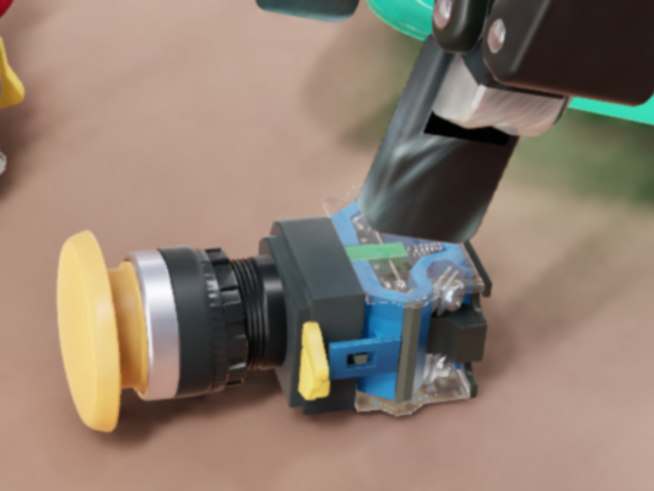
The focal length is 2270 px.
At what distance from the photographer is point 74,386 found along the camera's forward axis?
0.434 metres

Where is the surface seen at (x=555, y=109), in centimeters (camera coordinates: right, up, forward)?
(3.8, 2.2, 37.5)

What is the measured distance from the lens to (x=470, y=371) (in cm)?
45.2

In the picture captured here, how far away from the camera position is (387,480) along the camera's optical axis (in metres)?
0.434

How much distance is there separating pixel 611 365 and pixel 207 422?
83mm

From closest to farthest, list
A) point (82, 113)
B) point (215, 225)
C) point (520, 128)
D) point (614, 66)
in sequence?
point (614, 66) → point (520, 128) → point (215, 225) → point (82, 113)

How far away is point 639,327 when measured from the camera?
47.0 centimetres

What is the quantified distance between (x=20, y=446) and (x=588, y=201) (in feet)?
0.467

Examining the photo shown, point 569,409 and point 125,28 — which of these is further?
point 125,28

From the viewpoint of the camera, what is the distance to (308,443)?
44.2 cm

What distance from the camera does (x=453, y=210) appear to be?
397mm

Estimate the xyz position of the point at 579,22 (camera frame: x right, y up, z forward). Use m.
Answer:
(0.039, 0.034, 0.346)

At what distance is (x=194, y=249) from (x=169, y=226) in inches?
2.35

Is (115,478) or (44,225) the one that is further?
(44,225)

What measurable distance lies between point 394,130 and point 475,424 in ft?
0.267

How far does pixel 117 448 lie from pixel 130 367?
20mm

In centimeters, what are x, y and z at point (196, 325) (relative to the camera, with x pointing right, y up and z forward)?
(-2.5, -1.5, 42.8)

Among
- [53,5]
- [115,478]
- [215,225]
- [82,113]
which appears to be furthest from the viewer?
[53,5]

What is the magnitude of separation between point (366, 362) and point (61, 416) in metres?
0.062

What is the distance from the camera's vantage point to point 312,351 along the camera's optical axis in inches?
16.80

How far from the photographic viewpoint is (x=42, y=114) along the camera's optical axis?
1.747ft

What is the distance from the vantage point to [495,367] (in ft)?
1.509

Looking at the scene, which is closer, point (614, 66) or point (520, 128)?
point (614, 66)
